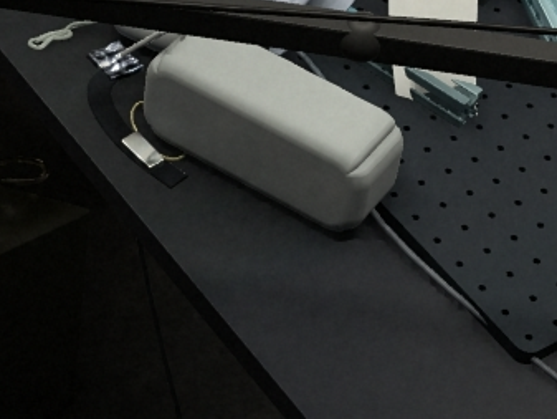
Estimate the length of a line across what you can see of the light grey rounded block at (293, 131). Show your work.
Physical size ≈ 19.0 cm
Opposite edges: (155, 57), (393, 186)
Size in the image = √((393 - 155)² + (186 - 57)²) = 271 px
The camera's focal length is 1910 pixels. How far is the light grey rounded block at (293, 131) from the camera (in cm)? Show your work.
Distance from the camera = focal length × physical size / size in the image = 1910 × 19.0 / 271 = 133.9 cm
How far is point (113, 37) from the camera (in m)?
1.463
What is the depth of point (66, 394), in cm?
223.6
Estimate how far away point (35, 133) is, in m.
2.568
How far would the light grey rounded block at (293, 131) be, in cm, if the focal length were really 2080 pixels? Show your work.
Distance from the camera = focal length × physical size / size in the image = 2080 × 19.0 / 271 = 145.8 cm
